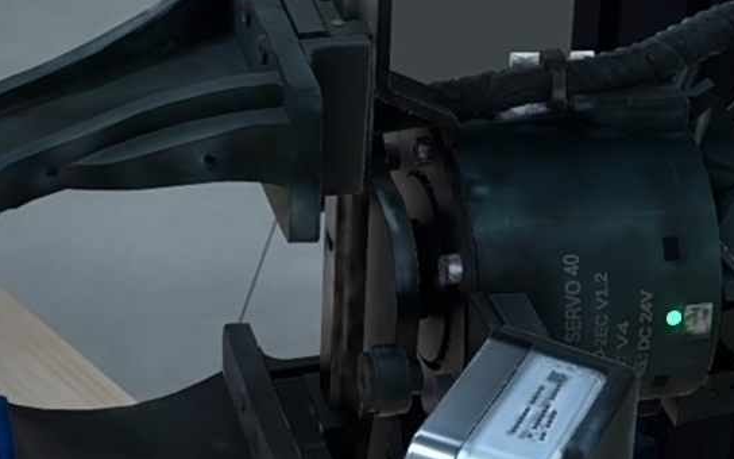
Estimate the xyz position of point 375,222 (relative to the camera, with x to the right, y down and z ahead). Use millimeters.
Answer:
(2, -1, 540)

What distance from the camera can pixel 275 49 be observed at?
1.652 feet

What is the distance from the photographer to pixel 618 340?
1.748 feet

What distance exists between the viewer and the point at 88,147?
1.648 feet

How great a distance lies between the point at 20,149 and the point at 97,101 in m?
0.021

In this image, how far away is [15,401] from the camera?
0.822 metres

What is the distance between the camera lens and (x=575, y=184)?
52.9cm

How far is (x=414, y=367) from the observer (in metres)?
0.525

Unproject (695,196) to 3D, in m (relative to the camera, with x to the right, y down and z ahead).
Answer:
(0.059, -0.006, 0.533)

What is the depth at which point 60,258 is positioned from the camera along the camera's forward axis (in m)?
2.340

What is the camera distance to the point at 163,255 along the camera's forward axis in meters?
2.349

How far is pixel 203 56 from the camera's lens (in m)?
0.530

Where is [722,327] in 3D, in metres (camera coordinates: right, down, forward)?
(0.064, 0.018, 0.537)
